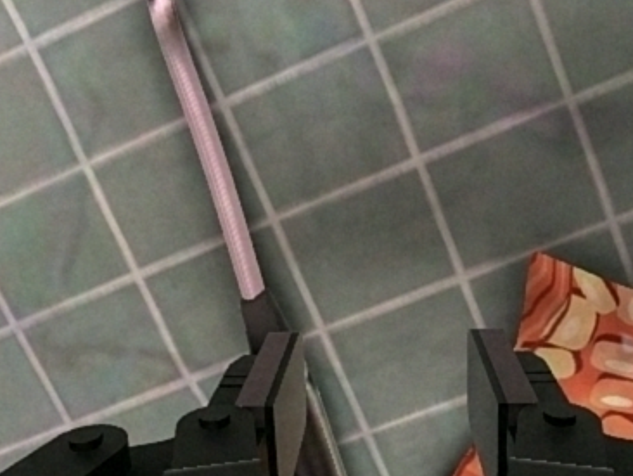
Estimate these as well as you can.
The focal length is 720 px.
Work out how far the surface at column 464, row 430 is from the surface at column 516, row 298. 0.048 m
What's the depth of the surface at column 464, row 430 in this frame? 0.237 m
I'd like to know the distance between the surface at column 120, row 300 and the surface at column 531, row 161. 0.137 m
